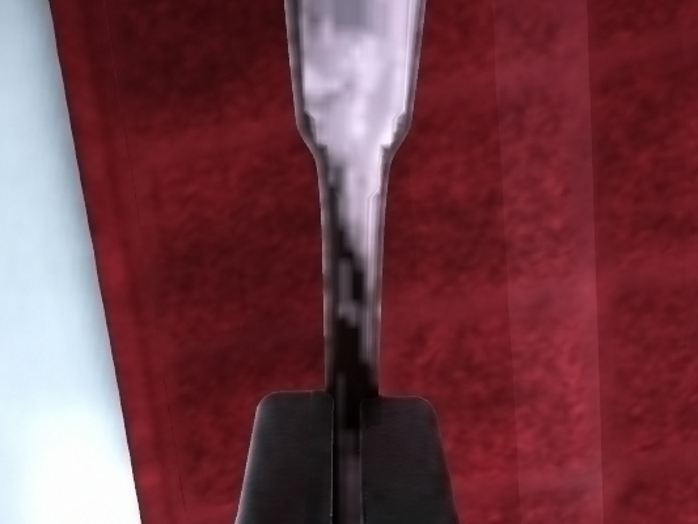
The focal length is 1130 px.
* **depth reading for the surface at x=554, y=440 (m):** 0.180
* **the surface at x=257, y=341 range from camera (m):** 0.177
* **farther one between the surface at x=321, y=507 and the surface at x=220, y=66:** surface at x=220, y=66
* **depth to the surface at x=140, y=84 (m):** 0.162
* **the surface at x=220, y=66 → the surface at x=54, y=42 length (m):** 0.026
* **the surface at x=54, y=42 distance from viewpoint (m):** 0.167
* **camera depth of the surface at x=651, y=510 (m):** 0.184
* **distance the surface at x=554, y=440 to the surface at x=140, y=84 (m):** 0.085
